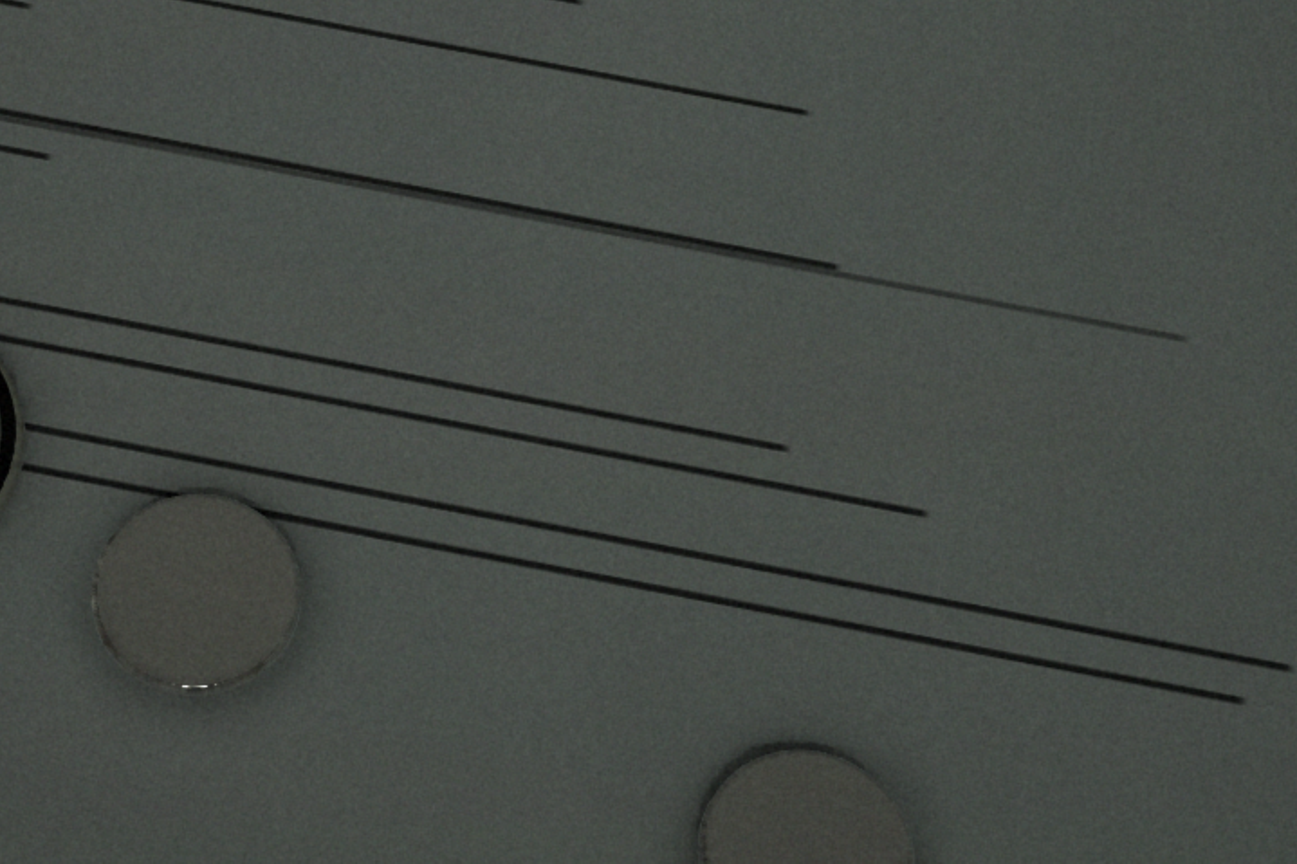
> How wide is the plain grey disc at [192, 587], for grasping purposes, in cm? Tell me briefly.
roughly 2.0 cm
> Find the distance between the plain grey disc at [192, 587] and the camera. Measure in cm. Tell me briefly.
The depth is 22.5 cm.
